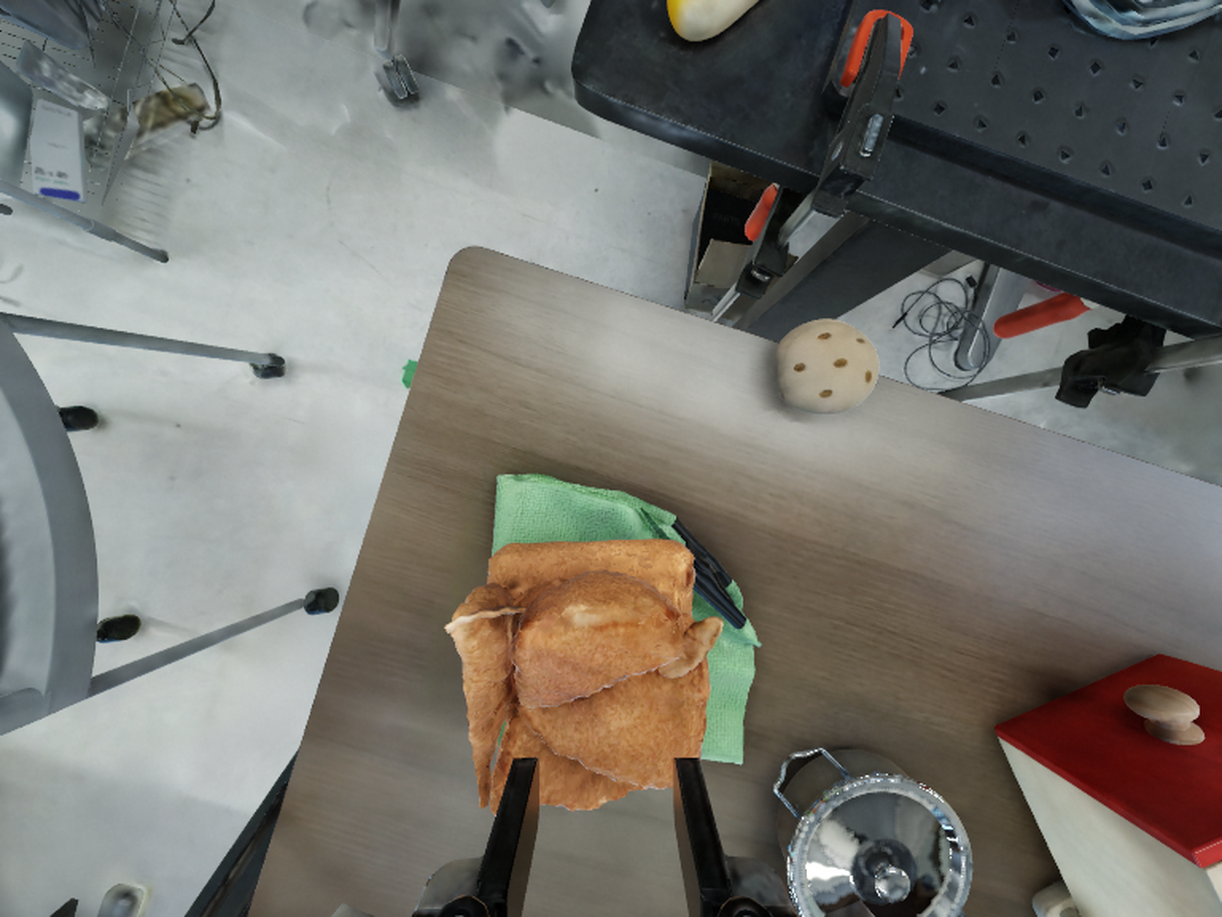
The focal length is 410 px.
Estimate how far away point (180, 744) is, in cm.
93.1
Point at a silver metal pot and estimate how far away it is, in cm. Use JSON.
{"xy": [826, 771], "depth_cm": 23.4}
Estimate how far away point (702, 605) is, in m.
0.23
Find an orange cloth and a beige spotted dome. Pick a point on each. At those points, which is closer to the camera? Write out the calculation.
Orange cloth: pixel (637, 690), depth ≈ 17.0 cm
Beige spotted dome: pixel (839, 381), depth ≈ 21.5 cm
Comparison: 17.0 < 21.5
Closer to the camera: orange cloth
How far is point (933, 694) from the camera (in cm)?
25.0
